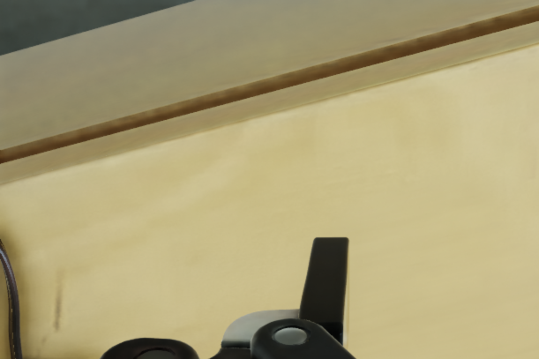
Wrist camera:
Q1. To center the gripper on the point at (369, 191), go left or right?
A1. left

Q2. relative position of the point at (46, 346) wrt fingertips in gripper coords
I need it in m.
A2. left by 0.139; down by 0.067; forward by 0.077

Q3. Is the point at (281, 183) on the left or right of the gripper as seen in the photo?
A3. left

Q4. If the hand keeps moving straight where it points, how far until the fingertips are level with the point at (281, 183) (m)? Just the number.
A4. 0.074

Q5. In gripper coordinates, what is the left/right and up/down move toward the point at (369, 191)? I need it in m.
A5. left by 0.031; down by 0.010

